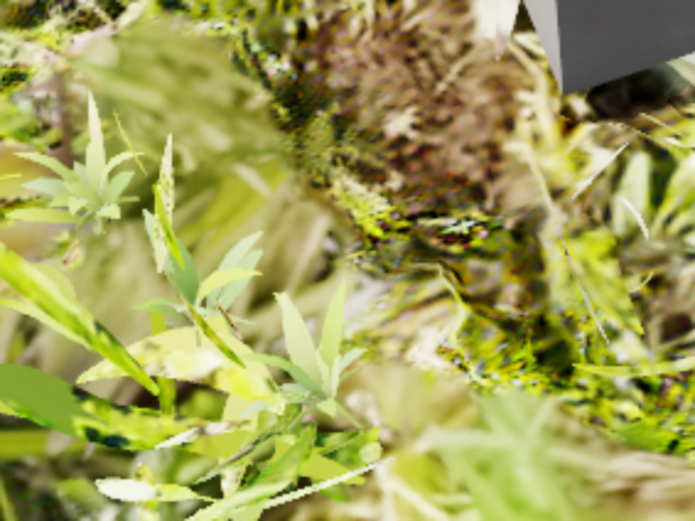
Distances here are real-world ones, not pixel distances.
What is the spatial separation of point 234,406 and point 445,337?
0.06m

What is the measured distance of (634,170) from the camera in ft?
2.04

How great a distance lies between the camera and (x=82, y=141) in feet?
2.15

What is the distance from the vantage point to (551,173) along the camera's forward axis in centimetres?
62.8

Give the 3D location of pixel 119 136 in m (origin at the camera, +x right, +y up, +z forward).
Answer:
(-0.061, 0.033, 0.654)

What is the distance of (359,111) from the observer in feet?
2.13

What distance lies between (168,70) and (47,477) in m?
0.12

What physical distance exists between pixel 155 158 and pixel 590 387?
0.13m

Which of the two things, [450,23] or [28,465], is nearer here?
[28,465]

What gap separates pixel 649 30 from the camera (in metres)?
0.61

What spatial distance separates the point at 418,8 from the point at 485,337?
102mm

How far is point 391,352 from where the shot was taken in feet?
2.01

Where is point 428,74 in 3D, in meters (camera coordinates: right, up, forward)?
(0.022, 0.050, 0.650)

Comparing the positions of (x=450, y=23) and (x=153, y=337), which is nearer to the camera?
(x=153, y=337)

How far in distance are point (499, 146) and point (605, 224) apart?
36 millimetres

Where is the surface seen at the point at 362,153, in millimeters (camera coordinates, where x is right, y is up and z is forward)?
(4, 28, 645)

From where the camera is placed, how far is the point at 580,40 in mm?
605

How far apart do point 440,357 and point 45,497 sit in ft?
0.34

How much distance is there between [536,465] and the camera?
58.9 centimetres

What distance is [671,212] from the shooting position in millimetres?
621
